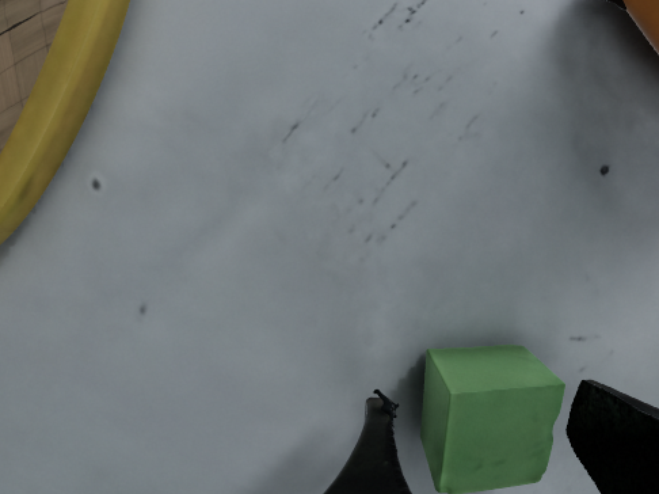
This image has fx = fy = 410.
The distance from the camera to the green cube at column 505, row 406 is 95 mm.
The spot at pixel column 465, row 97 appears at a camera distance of 120 mm.
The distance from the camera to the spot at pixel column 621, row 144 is 119 mm.
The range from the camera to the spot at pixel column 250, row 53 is 120 mm.
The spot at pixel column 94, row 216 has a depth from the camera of 127 mm.
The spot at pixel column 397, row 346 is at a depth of 129 mm.
